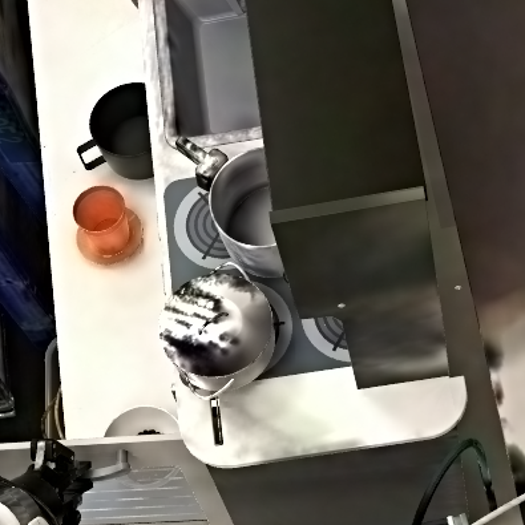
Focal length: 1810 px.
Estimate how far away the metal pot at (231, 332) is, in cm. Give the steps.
Actual size ≈ 12.1 cm
Edge pixels: (158, 325), (272, 325)
Apparent size = 272 - 158 = 114 px
Distance = focal length · actual size / apparent size = 1810 · 12.1 / 114 = 192.1 cm
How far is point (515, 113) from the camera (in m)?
2.07
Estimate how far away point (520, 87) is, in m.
2.09
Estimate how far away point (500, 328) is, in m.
1.94
